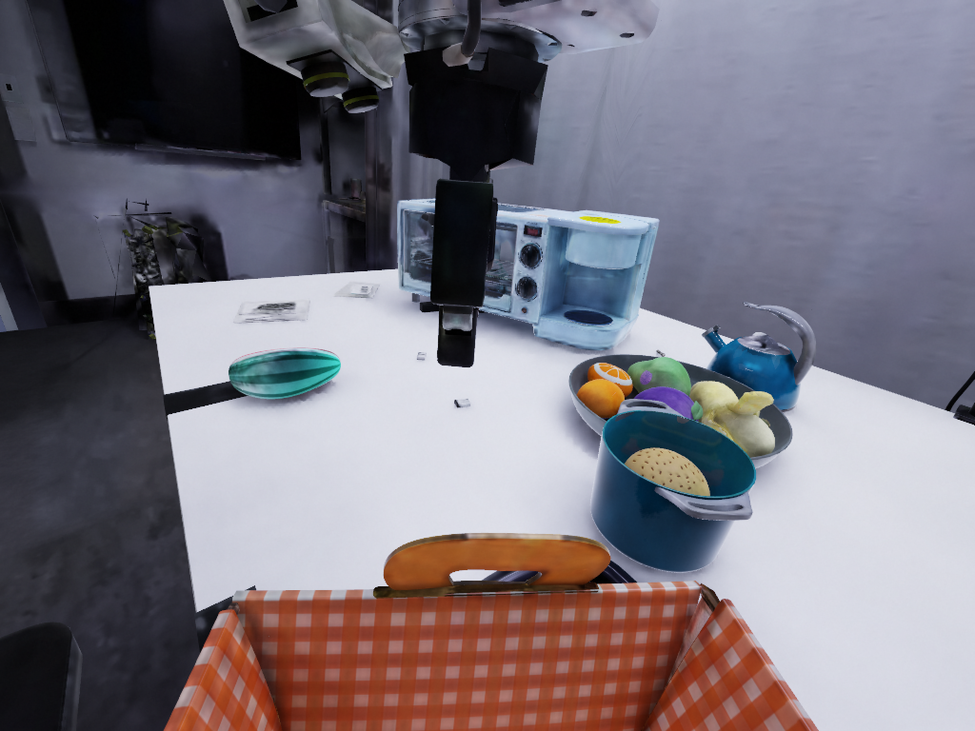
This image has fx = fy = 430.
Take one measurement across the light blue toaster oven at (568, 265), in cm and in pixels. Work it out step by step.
Actual size ~ 22.0 cm
Edge pixels: (555, 342), (579, 211)
Size in pixels = sqrt((579 - 555)**2 + (342 - 211)**2) = 133 px
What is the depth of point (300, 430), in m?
0.460
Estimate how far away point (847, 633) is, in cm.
29.5
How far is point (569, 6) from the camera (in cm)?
16.7
